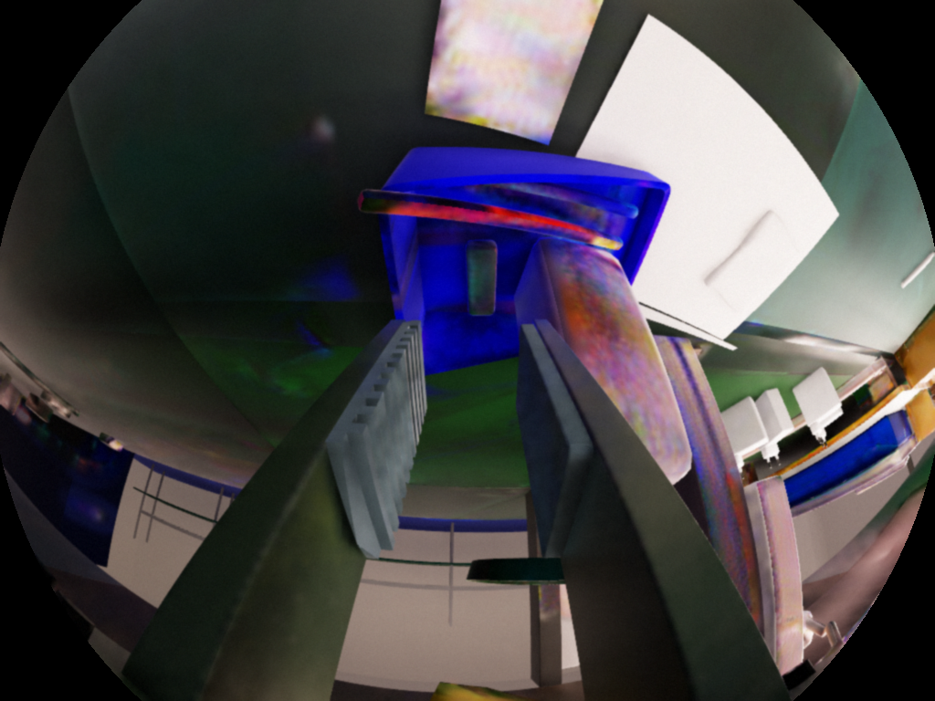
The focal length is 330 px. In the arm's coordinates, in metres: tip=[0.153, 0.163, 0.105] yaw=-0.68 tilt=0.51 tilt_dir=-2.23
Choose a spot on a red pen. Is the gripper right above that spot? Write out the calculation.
Red pen: at (373, 200)
Where the gripper would land: (469, 193)
Offset right in the picture ≈ -0.029 m
Offset up in the picture ≈ 0.024 m (measured in the arm's xy plane; from this camera angle, the point appears below the landing spot)
Picture right, in the arm's axes = (cos(yaw), sin(yaw)) = (cos(-0.68), sin(-0.68)) = (0.778, -0.629)
Picture up, in the arm's axes = (-sin(yaw), cos(yaw)) = (0.629, 0.778)
Move = offset right × picture right + offset up × picture up = -0.029 × (0.778, -0.629) + 0.024 × (0.629, 0.778) = (-0.007, 0.037) m
Target = tip + move = (0.153, 0.163) + (-0.007, 0.037) = (0.146, 0.200) m
Length of the move = √((-0.007)² + 0.037²) = 0.038 m
Lined up (within 0.02 m)? 0.038 ≥ 0.02, so no
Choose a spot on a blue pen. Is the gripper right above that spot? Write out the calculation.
Blue pen: at (590, 202)
Where the gripper would land: (469, 193)
Offset right in the picture ≈ 0.056 m
Offset up in the picture ≈ 0.001 m
Picture right, in the arm's axes = (cos(yaw), sin(yaw)) = (cos(-0.68), sin(-0.68)) = (0.778, -0.629)
Picture up, in the arm's axes = (-sin(yaw), cos(yaw)) = (0.629, 0.778)
Move = offset right × picture right + offset up × picture up = 0.056 × (0.778, -0.629) + 0.001 × (0.629, 0.778) = (0.044, -0.034) m
Target = tip + move = (0.153, 0.163) + (0.044, -0.034) = (0.197, 0.129) m
Length of the move = √(0.044² + (-0.034)²) = 0.056 m
Lined up (within 0.02 m)? 0.056 ≥ 0.02, so no
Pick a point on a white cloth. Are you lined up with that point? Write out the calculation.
White cloth: at (772, 241)
Where the gripper would land: (469, 193)
Offset right in the picture ≈ 0.194 m
Offset up in the picture ≈ -0.004 m
Picture right, in the arm's axes = (cos(yaw), sin(yaw)) = (cos(-0.68), sin(-0.68)) = (0.778, -0.629)
Picture up, in the arm's axes = (-sin(yaw), cos(yaw)) = (0.629, 0.778)
Move = offset right × picture right + offset up × picture up = 0.194 × (0.778, -0.629) + (-0.004) × (0.629, 0.778) = (0.148, -0.125) m
Target = tip + move = (0.153, 0.163) + (0.148, -0.125) = (0.301, 0.038) m
Length of the move = √(0.148² + (-0.125)²) = 0.194 m
Lined up (within 0.02 m)? 0.194 ≥ 0.02, so no
